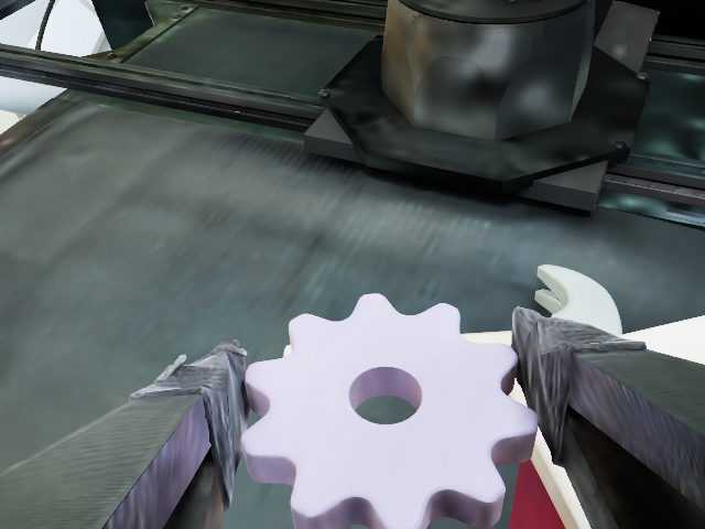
Looking through the camera, the point at [362, 505] is about 12 centimeters away.
The direct distance between the purple gear wheel at [380, 460] and the point at [579, 526] works out to 8 centimeters.
The distance from the point at [362, 505] to the point at [163, 46] is 59 centimeters.
